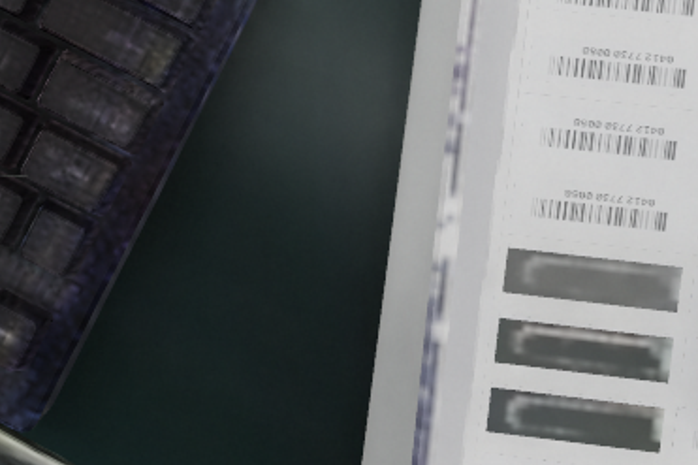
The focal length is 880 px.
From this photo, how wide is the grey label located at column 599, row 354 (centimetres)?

1.1 centimetres.

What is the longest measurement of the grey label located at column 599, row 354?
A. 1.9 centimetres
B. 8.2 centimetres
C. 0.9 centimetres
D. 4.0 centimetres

D. 4.0 centimetres

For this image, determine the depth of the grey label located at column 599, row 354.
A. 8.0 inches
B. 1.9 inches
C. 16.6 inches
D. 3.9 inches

A. 8.0 inches

